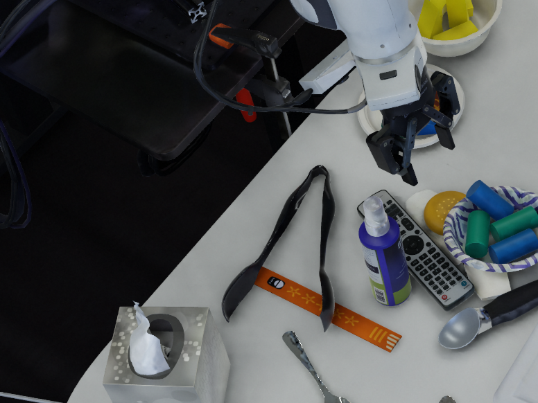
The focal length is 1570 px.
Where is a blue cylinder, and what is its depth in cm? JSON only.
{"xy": [507, 253], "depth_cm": 200.0}
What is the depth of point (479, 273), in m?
2.026
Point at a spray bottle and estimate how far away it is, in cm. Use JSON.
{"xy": [379, 262], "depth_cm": 193.8}
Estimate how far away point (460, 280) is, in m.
2.007
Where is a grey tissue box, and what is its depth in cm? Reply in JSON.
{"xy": [170, 392], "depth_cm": 185.6}
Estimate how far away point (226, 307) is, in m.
2.038
